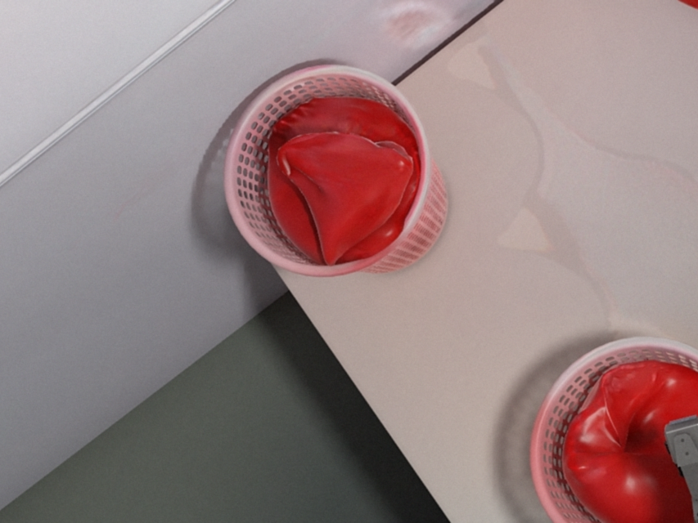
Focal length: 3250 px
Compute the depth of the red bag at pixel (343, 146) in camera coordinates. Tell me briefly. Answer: The red bag at pixel (343, 146) sits about 440 cm away.
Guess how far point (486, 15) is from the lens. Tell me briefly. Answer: That's 476 cm.
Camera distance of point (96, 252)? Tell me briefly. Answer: About 474 cm from the camera.
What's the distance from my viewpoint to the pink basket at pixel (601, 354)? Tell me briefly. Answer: The camera is 431 cm from the pink basket at pixel (601, 354).
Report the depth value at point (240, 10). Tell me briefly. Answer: The camera is 438 cm from point (240, 10).
